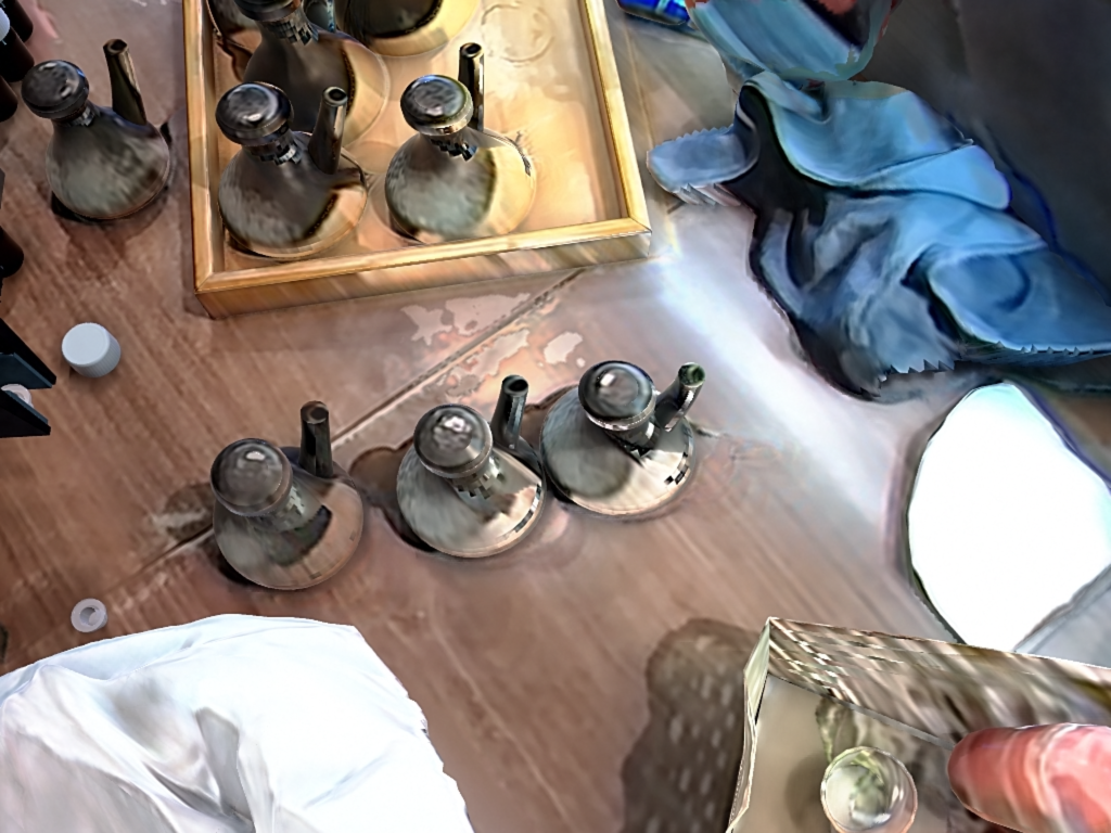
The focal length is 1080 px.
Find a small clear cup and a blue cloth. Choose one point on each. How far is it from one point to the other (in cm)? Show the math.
Small clear cup: at (853, 796), depth ≈ 51.7 cm
Blue cloth: at (932, 285), depth ≈ 54.4 cm
Gap in the image plane ≈ 25.2 cm
Depth gap = 54.4 - 51.7 = 2.7 cm
Total distance = sqrt(gap in the image plane^2 + depth gap^2) = sqrt(25.2^2 + 2.7^2) = 25.3 cm
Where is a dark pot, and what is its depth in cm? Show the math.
Location: (283, 489)
Edge pixels: (213, 529), (351, 478)
Apparent size = sqrt((351 - 213)^2 + (529 - 478)^2) = 147 px
Real size ≈ 7.2 cm
Distance from the camera = focal length * real size / apparent size = 1080 * 7.2 / 147 = 52.9 cm
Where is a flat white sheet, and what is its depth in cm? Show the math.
Location: (970, 502)
Edge pixels: (926, 442), (1075, 606)
Apparent size = sqrt((1075 - 926)^2 + (606 - 442)^2) = 222 px
Real size ≈ 10.9 cm
Distance from the camera = focal length * real size / apparent size = 1080 * 10.9 / 222 = 53.0 cm
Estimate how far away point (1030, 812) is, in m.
0.463
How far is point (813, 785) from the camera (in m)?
0.521
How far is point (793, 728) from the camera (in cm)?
53.1
